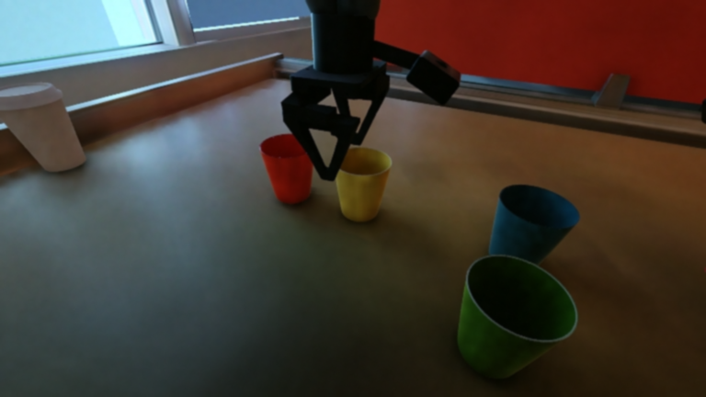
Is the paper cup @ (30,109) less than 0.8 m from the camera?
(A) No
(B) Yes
(B)

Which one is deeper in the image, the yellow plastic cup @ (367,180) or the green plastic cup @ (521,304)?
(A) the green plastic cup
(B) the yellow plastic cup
(B)

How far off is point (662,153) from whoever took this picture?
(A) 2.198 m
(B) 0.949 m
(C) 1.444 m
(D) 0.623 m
(D)

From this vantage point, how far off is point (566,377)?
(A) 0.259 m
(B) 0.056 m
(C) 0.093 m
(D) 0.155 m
(A)

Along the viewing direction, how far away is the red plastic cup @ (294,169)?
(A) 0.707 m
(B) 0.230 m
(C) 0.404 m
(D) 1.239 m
(C)

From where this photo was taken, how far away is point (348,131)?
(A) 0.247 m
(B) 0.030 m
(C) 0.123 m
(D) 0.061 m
(A)

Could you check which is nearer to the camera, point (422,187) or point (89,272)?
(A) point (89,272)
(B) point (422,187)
(A)

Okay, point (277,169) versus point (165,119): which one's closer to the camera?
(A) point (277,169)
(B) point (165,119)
(A)

